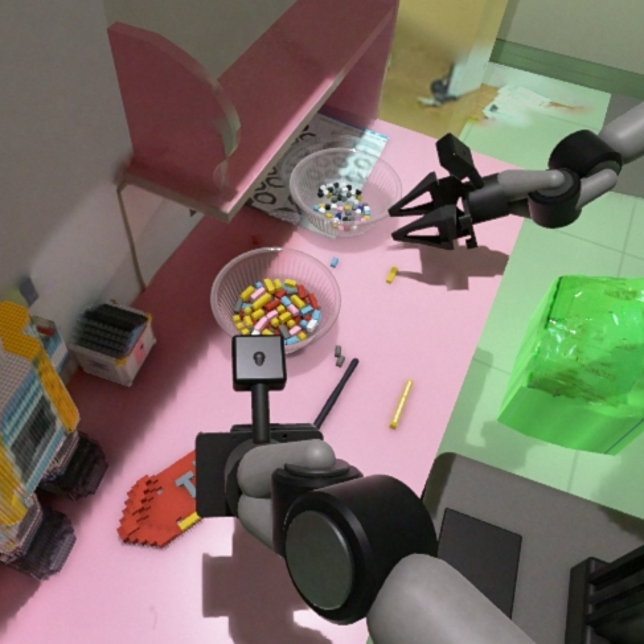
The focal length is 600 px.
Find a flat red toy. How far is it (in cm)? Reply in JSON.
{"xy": [144, 501], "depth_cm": 64.4}
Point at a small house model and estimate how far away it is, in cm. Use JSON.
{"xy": [113, 325], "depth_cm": 70.5}
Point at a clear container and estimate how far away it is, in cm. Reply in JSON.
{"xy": [385, 179], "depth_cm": 90.6}
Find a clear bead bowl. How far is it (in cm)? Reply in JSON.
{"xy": [327, 283], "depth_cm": 77.9}
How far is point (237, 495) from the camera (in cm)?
42.3
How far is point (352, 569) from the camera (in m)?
0.279
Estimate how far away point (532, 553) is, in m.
1.139
